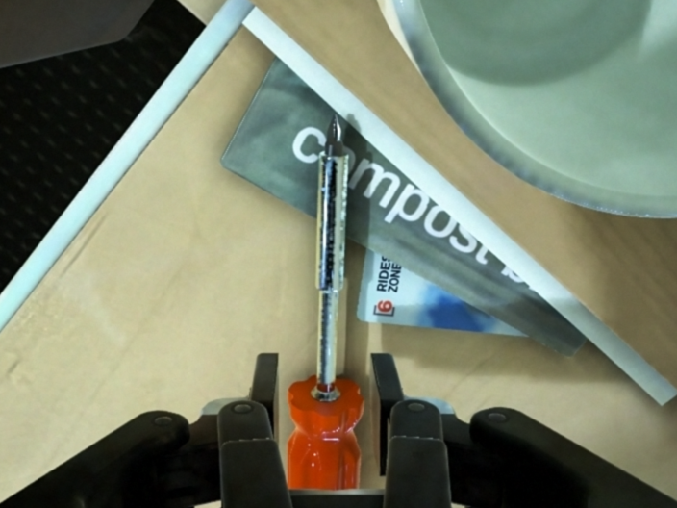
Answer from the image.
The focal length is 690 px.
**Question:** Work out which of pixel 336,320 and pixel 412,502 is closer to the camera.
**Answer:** Pixel 412,502 is nearer the lens.

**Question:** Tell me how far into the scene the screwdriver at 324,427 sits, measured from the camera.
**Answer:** Looks like 9.7 inches.

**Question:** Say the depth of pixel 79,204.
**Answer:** The camera is 9.6 inches from pixel 79,204.

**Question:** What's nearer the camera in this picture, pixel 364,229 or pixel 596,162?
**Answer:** Pixel 596,162 is in front.

